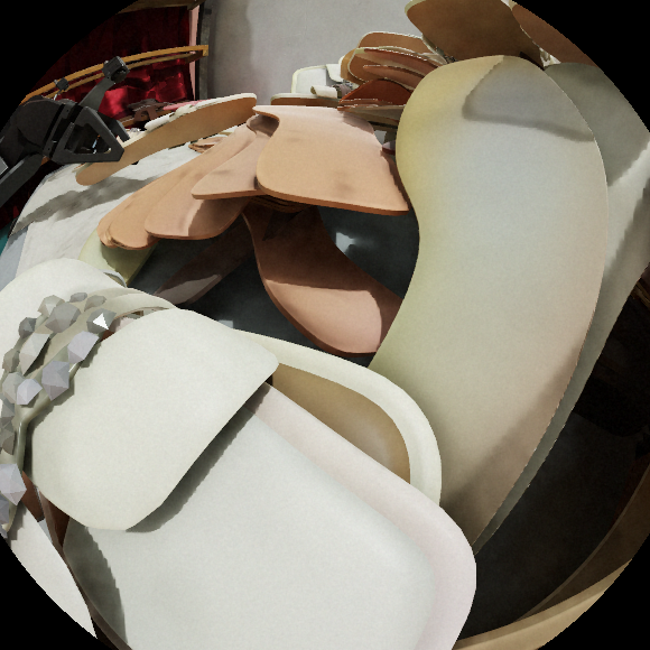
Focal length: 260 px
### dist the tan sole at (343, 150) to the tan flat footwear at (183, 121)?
about 226mm

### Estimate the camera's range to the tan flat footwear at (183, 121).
about 190mm

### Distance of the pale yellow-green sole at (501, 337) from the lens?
about 48mm

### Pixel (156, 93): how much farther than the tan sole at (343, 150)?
about 541mm

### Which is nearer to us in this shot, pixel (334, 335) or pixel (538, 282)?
pixel (538, 282)

